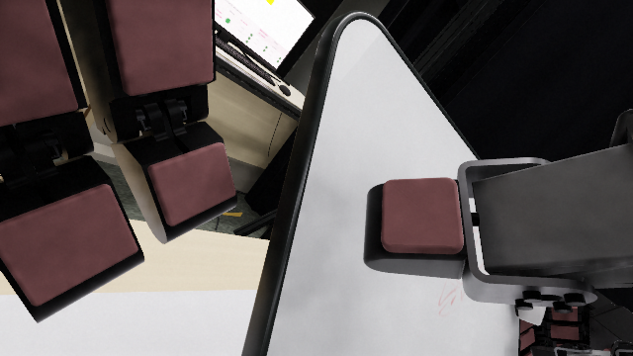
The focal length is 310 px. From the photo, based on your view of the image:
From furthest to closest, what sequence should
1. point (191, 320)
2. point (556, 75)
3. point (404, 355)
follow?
point (556, 75) → point (191, 320) → point (404, 355)

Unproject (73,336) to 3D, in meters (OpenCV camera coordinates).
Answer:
(-0.150, 0.098, 0.192)

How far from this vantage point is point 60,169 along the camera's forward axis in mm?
77

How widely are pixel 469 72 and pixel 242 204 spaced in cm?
146.3

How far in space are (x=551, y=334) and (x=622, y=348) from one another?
0.154 meters

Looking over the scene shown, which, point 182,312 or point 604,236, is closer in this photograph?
point 604,236

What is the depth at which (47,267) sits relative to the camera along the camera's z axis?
0.070 meters

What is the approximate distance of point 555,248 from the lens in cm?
7.1

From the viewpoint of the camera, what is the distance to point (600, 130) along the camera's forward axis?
1247mm

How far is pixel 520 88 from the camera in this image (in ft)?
4.600

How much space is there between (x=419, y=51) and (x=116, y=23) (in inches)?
65.07

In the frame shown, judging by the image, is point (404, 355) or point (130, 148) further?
point (404, 355)

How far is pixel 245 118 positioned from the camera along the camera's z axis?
1.669 metres

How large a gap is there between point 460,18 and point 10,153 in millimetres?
1557

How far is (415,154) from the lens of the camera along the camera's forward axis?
0.159 m

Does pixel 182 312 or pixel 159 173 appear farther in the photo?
pixel 182 312

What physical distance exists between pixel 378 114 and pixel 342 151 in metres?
0.031

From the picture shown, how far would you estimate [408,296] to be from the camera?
15.0cm

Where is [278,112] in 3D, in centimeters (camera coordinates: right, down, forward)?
(-21.5, -37.1, 175.3)

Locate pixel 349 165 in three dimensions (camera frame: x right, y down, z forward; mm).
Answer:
(12, -5, 116)

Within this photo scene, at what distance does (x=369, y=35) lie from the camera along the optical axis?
0.417 ft

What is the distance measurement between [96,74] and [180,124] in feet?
0.081

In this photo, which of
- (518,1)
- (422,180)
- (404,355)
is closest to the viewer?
(422,180)
